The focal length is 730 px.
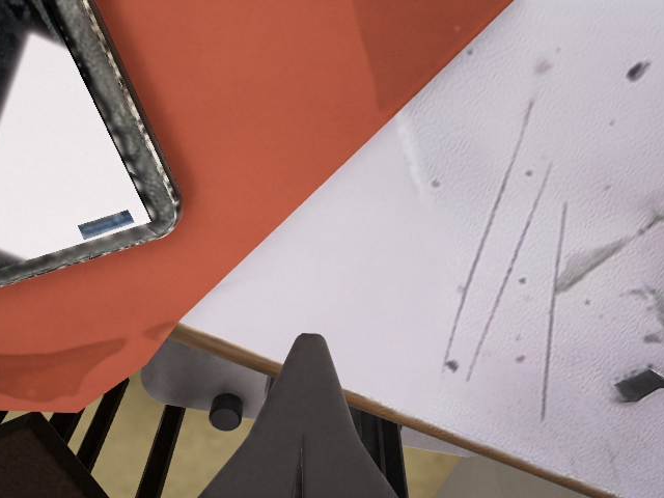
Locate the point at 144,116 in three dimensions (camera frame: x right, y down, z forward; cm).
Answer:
(-4.3, -3.1, 17.0)

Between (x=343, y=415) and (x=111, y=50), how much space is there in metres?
0.10

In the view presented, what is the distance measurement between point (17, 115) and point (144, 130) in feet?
0.09

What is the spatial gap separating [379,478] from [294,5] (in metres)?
0.11

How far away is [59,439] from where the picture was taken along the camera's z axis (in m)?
0.63

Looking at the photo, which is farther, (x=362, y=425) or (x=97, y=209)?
(x=362, y=425)

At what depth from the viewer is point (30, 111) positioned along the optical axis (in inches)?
6.52

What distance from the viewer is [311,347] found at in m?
0.12

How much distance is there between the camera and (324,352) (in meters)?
0.12

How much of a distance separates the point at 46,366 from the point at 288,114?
101 mm

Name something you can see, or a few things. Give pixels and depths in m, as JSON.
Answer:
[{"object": "black shard", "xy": [644, 379], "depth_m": 0.208}]

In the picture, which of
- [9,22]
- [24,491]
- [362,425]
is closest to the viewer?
[9,22]

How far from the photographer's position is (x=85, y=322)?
200 mm

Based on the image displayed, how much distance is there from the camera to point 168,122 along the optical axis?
6.92 inches

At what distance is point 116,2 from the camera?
16.4 centimetres

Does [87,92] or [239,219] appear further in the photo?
[239,219]

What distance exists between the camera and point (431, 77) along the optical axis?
0.17 m

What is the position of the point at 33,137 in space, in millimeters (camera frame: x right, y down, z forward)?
(-68, -26, 168)
